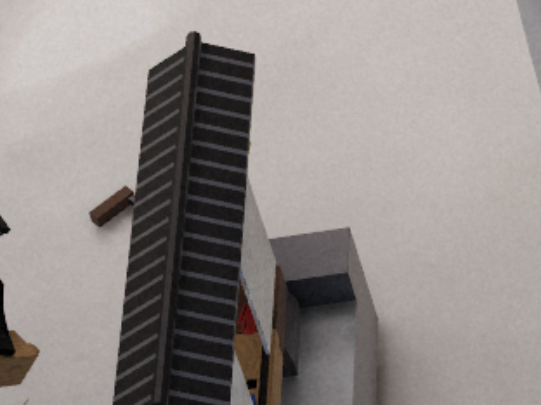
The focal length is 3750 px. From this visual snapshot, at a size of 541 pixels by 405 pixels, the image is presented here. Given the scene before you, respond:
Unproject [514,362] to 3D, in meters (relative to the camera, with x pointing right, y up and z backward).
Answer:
(0.197, -0.130, -3.040)

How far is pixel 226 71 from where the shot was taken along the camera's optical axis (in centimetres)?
283.9

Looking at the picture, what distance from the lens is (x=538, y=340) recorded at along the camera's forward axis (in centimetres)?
305.3

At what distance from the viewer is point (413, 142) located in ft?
10.727

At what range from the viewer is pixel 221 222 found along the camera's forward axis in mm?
2717

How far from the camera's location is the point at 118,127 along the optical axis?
11.099ft

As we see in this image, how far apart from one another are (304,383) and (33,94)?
1.932 ft

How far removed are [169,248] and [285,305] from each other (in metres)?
0.330

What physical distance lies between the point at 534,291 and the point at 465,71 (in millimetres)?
300

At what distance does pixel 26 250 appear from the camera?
3289 millimetres

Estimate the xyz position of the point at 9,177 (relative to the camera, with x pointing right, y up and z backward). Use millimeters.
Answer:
(-234, 23, -3368)

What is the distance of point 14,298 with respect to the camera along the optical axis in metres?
3.245

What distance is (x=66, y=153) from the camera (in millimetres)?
3373

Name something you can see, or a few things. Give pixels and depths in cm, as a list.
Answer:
- miniature roofed structure (188, 227): 270.5 cm

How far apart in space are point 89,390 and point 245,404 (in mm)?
393
